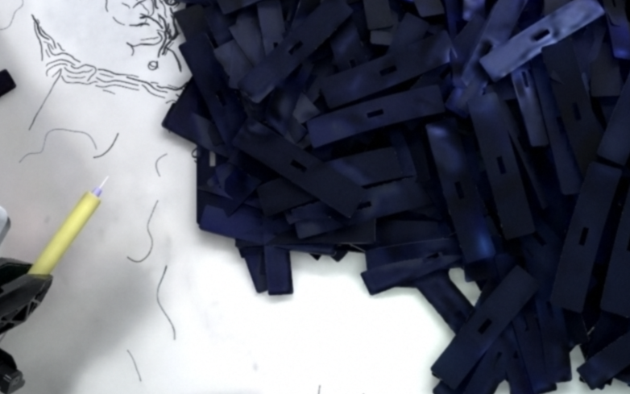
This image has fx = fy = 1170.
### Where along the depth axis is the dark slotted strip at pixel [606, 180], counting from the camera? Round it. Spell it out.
Seventy-seven centimetres

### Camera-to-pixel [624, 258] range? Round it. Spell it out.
Seventy-six centimetres

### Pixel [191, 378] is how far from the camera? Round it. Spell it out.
Seventy-eight centimetres

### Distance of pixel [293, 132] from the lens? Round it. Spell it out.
Eighty-one centimetres

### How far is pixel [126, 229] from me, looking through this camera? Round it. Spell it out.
Eighty-two centimetres

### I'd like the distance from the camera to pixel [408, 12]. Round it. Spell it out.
Eighty-three centimetres

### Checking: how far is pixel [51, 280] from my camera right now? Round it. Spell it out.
Seventy-five centimetres

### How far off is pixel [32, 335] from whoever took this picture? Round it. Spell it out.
Eighty centimetres

